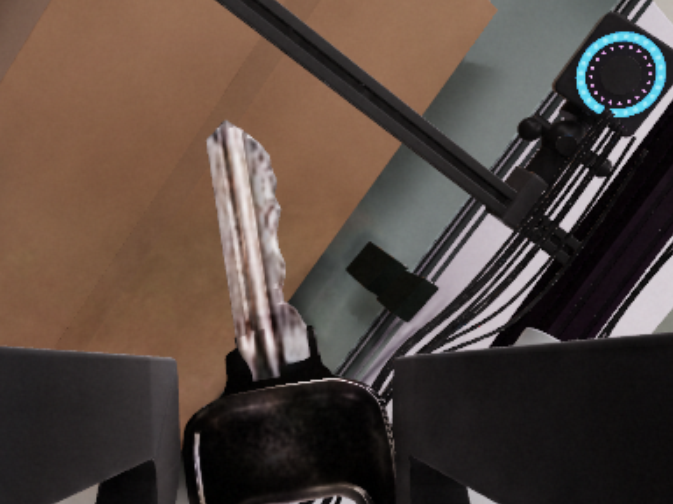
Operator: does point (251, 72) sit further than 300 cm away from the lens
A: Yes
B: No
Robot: B: No
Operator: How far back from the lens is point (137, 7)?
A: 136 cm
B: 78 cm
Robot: A: 136 cm
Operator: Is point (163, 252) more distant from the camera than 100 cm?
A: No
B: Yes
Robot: B: Yes
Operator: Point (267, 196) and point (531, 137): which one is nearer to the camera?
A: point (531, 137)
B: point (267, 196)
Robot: B: point (267, 196)
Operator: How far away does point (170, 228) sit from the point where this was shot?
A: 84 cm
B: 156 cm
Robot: B: 156 cm
